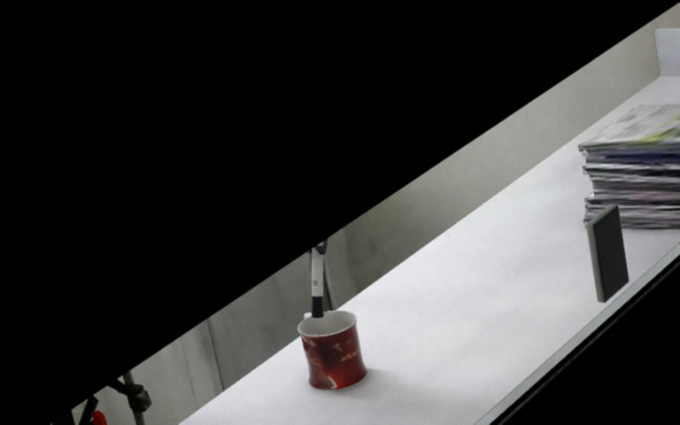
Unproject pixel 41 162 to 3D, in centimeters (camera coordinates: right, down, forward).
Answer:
(-27.8, -4.6, 175.0)

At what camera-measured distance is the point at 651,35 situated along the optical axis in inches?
159.75

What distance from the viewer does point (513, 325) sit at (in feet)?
9.75

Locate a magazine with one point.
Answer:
[632, 210]

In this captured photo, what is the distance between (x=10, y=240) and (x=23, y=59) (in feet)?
0.54

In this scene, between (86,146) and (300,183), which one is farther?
(300,183)

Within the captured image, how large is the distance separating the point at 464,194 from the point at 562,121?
35.9 centimetres

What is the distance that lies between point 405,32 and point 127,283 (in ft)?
1.76

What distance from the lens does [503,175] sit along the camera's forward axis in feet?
14.54

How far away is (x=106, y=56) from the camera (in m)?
1.81

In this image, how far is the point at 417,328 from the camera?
3.03 metres

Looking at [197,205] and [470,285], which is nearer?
[197,205]

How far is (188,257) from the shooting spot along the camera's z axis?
1924 mm

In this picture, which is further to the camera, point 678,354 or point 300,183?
point 678,354

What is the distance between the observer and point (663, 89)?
395.9 cm

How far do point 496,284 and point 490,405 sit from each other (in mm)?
450

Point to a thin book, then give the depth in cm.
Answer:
[652,121], 331.3 cm

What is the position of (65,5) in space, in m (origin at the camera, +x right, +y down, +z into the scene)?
(-0.257, -0.194, 1.764)

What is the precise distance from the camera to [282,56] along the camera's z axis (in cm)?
202.9
